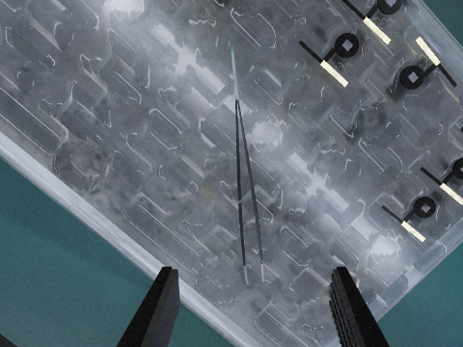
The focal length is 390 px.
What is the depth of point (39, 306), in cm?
24.8
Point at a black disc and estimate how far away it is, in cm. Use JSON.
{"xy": [426, 206], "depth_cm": 24.1}
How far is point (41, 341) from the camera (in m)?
0.253
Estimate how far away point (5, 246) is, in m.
0.239
